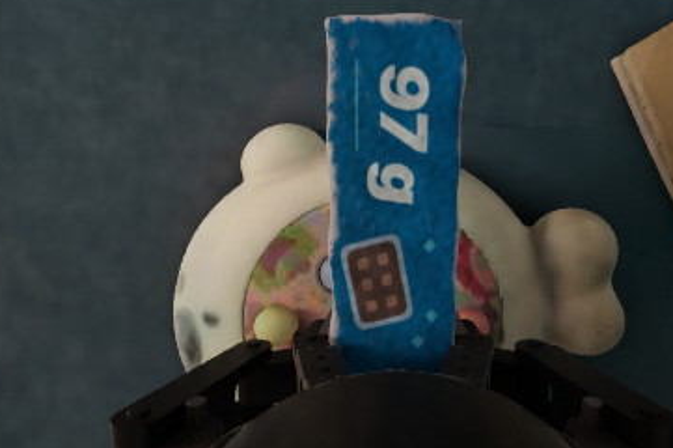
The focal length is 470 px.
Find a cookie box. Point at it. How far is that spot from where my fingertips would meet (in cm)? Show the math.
Where the fingertips would meet: pixel (392, 334), depth ≈ 20.3 cm
Cookie box: pixel (414, 84), depth ≈ 15.0 cm
Forward = object depth − fingertip depth = 15.0 − 20.3 = -5.3 cm
Right of the fingertips ≈ 0.7 cm
Down from the fingertips ≈ -8.9 cm
Total distance = √(forward² + right² + down²) = √((-5.3)² + 0.7² + (-8.9)²) = 10.4 cm
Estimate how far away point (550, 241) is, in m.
0.261
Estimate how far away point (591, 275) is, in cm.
25.1
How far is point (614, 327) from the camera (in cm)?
25.0
